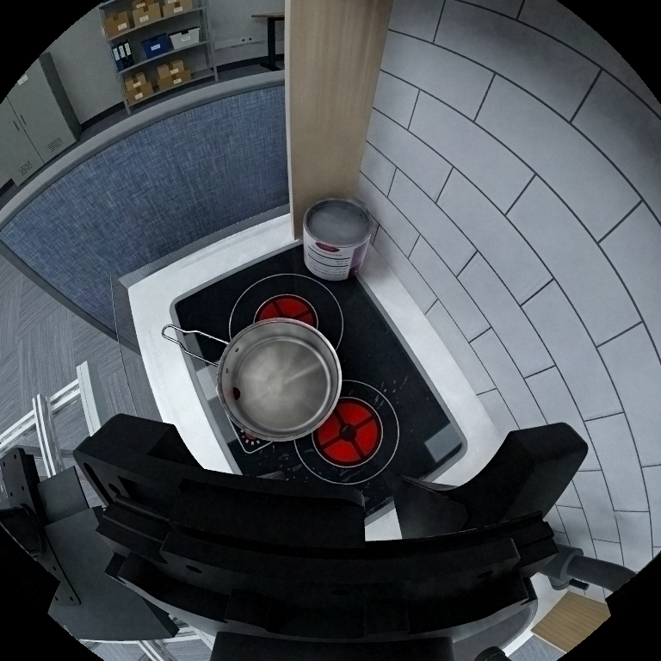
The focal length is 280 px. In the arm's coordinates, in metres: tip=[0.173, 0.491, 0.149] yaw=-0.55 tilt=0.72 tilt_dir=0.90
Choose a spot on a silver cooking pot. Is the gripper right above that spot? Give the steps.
Silver cooking pot: at (275, 373)
Spot straight below the gripper: (329, 466)
Offset right in the image ≈ -0.049 m
Offset up in the image ≈ 0.079 m
Image right, in the arm's axes = (cos(yaw), sin(yaw)) = (cos(-0.55), sin(-0.55)) = (0.853, -0.523)
Image up, in the arm's axes = (-sin(yaw), cos(yaw)) = (0.523, 0.853)
Move = offset right × image right + offset up × image up = -0.049 × (0.853, -0.523) + 0.079 × (0.523, 0.853) = (0.000, 0.093) m
New position = tip + move = (0.173, 0.491) + (0.000, 0.093) = (0.173, 0.584) m
Distance to move = √(0.000² + 0.093²) = 0.093 m
Lined up (within 0.02 m)? 0.093 ≥ 0.02, so no
